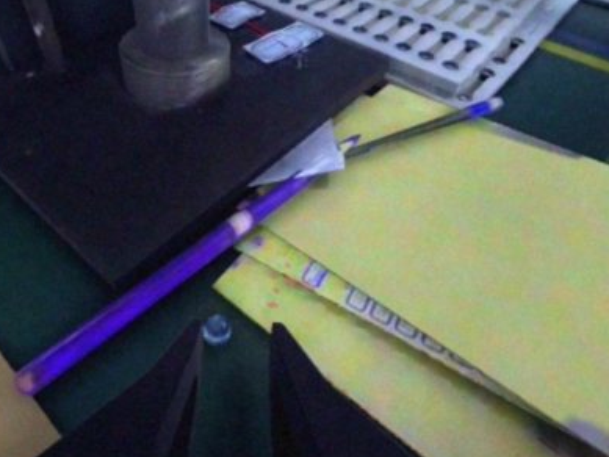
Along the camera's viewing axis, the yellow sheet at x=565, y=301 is 6.5 inches out.
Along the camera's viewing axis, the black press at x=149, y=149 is 6.7 inches out.
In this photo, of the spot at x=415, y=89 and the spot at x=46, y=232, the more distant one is the spot at x=415, y=89.
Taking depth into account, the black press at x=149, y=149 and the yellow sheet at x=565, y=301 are 6.9 inches apart.
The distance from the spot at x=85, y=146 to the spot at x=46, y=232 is 1.7 inches.
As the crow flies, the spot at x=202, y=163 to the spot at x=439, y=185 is 4.3 inches.
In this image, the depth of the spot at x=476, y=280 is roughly 6.5 inches.
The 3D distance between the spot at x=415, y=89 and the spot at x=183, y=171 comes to 6.2 inches.
